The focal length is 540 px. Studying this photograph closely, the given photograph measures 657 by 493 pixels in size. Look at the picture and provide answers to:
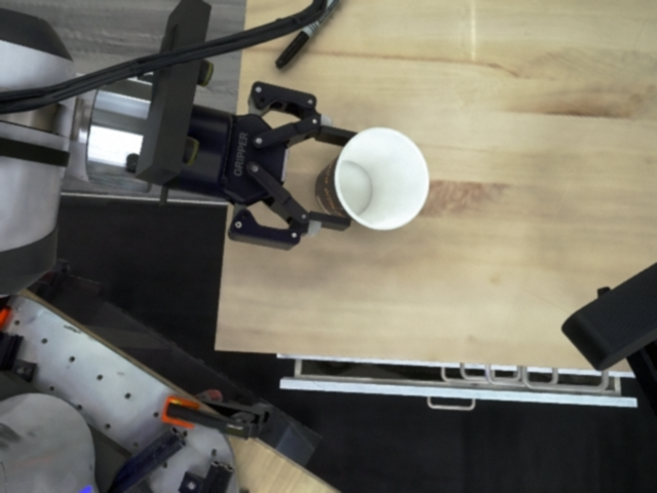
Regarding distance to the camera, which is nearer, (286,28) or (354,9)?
(286,28)

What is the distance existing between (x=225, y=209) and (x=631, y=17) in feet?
3.524

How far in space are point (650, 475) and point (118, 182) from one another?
1.491 metres

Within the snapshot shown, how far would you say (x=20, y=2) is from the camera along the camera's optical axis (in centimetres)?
159.3

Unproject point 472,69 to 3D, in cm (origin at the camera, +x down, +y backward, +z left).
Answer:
(-20.2, -61.5, -16.5)

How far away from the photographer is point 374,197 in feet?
1.860

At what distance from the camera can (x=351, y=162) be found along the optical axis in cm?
56.4

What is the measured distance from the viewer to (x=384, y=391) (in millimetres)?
1144

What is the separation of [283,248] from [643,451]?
133.7 cm

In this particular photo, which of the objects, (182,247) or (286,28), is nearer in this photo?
(286,28)

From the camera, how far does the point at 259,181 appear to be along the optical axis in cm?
45.4

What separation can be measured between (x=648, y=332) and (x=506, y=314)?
0.246 meters

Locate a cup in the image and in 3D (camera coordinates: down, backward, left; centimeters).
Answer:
(378, 166), at (-8.1, -54.6, -5.0)

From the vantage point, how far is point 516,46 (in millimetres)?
621

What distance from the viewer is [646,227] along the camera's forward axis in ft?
1.906

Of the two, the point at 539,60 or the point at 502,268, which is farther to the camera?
the point at 539,60

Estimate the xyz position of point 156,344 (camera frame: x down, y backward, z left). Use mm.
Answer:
(225, -1239, 395)

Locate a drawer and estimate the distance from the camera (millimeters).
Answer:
(545, 387), 658 millimeters

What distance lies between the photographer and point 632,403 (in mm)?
1149
